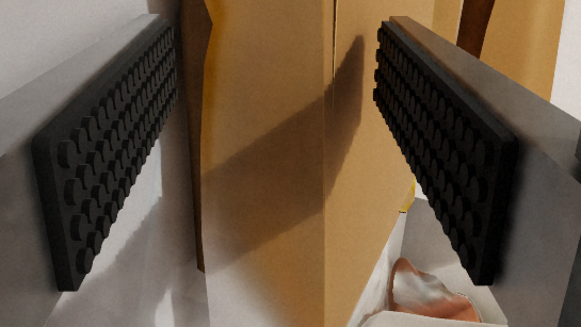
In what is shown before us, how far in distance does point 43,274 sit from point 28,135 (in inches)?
0.62

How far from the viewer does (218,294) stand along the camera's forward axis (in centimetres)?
14.9

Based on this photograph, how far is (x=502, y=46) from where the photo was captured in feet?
0.798

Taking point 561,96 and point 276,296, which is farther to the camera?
point 561,96

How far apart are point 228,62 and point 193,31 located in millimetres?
23

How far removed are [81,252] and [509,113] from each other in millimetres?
54

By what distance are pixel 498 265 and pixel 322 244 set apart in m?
0.068

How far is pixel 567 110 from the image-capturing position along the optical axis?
394 mm

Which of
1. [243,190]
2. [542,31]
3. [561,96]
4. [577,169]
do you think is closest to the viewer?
[577,169]

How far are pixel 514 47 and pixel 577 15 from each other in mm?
192

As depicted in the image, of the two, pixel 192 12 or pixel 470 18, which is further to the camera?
pixel 470 18

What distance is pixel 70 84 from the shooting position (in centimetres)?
7.3

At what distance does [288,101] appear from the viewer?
0.119 metres

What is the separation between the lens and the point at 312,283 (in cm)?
13.7

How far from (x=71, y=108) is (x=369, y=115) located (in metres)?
0.098

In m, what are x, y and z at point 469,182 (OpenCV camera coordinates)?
(0.022, 0.002, 0.068)

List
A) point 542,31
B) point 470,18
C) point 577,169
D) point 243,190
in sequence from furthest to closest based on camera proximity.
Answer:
point 470,18 → point 542,31 → point 243,190 → point 577,169

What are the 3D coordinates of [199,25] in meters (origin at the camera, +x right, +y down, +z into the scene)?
(-0.023, -0.035, 0.135)

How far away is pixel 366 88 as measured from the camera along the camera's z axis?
14.4 centimetres

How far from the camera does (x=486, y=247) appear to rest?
0.214 ft

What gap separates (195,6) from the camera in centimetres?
13.4

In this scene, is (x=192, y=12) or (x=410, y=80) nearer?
(x=410, y=80)

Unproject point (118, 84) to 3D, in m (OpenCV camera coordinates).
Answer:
(-0.026, -0.012, 0.082)
